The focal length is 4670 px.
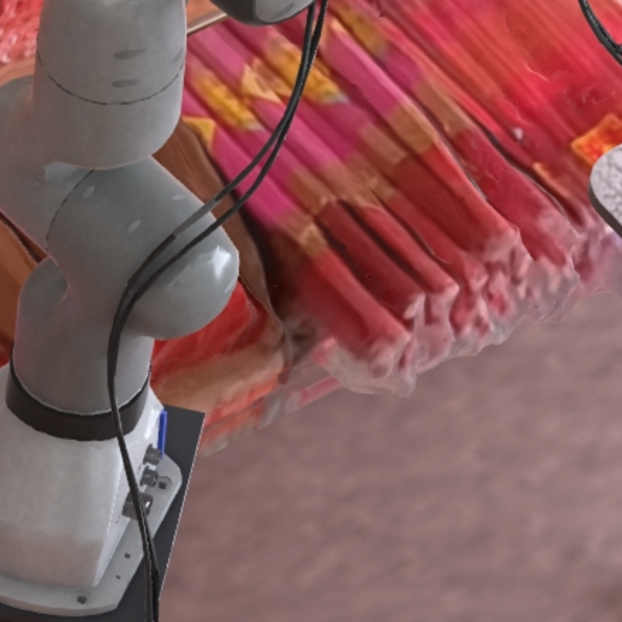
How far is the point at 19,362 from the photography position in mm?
3711

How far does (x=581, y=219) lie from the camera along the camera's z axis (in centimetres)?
448.9

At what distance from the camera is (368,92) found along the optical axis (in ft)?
14.863

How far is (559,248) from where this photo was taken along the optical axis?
4.469 metres

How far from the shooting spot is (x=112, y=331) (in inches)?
139.64

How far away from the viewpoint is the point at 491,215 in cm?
443.0

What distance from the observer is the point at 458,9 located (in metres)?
4.614

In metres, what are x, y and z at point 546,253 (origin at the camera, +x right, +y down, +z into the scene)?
(0.226, -0.055, 4.472)

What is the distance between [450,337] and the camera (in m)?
4.447

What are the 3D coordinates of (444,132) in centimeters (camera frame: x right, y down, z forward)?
(12.9, -17.3, 451.4)

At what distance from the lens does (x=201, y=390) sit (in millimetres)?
4455

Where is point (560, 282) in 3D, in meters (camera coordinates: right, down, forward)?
(0.240, -0.028, 4.479)
